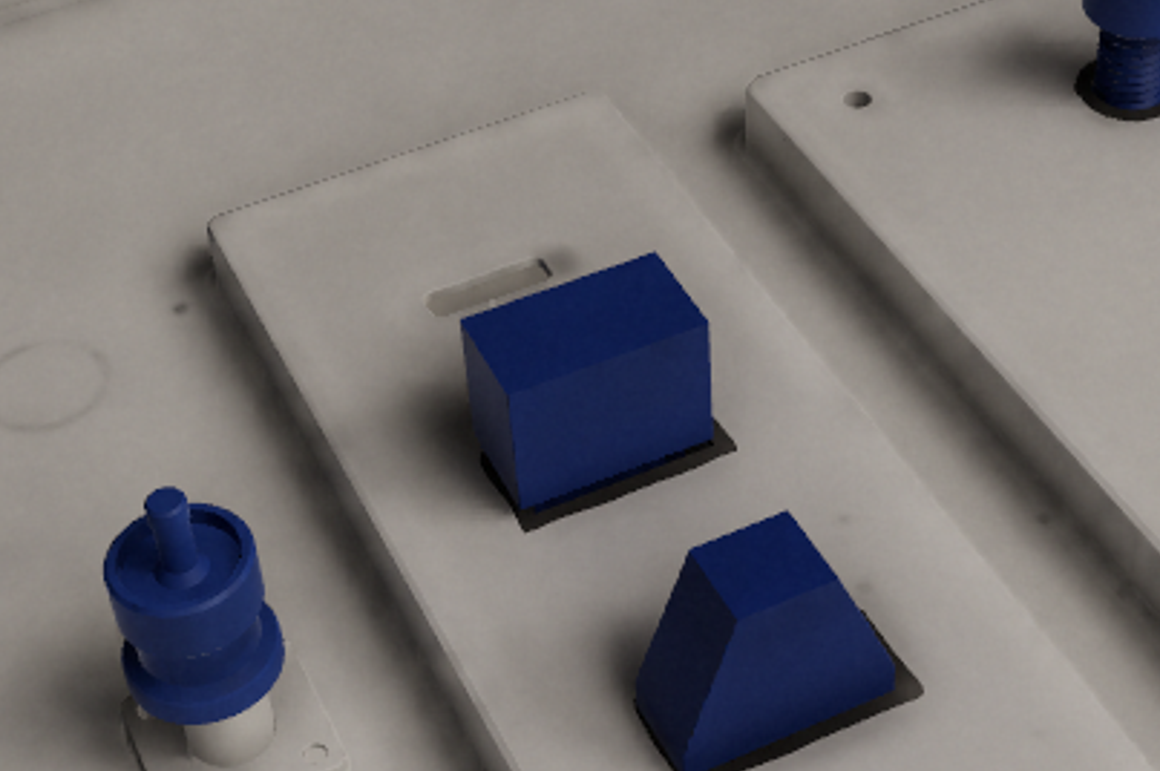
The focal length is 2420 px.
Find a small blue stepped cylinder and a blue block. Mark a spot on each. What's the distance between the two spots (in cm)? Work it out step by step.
Small blue stepped cylinder: at (217, 648), depth: about 21.2 cm
Blue block: at (582, 361), depth: about 23.0 cm
Offset in the image plane: about 4.0 cm
Depth offset = 23.0 - 21.2 = 1.8 cm
Total distance = sqrt(offset in the image plane^2 + depth offset^2) = sqrt(4.0^2 + 1.8^2) = 4.4 cm
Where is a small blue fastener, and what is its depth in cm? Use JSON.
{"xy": [1126, 7], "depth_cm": 26.9}
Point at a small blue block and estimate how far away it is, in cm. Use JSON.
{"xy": [752, 648], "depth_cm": 20.6}
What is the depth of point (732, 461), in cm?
24.3
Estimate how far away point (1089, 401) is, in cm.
24.6
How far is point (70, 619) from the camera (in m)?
0.243
